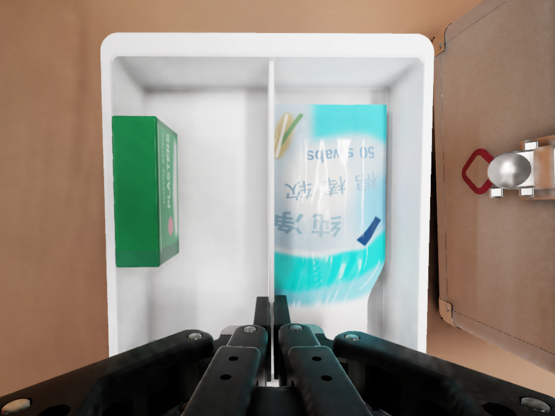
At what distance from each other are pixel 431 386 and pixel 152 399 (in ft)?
0.26

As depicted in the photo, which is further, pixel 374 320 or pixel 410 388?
pixel 374 320

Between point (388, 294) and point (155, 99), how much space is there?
0.16m

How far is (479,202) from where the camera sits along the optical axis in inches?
9.26

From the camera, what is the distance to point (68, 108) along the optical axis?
0.740 feet

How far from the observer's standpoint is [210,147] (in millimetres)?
172

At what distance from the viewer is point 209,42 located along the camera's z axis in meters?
0.14

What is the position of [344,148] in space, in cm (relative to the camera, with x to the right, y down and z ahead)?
(3.2, -2.8, 15.6)

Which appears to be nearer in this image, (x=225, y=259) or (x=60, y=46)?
(x=225, y=259)

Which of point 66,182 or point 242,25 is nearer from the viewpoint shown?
point 66,182

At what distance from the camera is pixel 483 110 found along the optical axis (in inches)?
9.03

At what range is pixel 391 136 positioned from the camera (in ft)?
0.56

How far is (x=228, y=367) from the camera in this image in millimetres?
75

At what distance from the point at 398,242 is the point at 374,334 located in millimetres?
56

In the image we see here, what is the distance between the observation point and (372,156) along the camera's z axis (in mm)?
158

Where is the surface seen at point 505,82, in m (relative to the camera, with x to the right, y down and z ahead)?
(0.145, -0.080, 0.212)

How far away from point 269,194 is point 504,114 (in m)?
0.17
